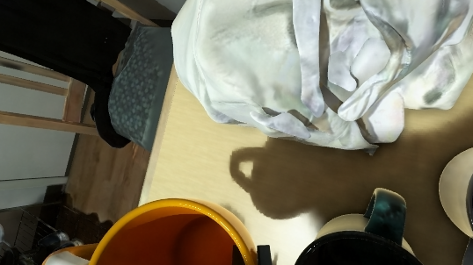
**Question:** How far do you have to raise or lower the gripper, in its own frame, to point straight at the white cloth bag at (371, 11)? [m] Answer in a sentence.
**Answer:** It's 0.139m up in the gripper's frame.

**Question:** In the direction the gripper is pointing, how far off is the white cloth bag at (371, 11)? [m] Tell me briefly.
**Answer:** About 0.046m, forward only.

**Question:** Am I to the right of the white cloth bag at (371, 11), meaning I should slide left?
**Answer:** No.

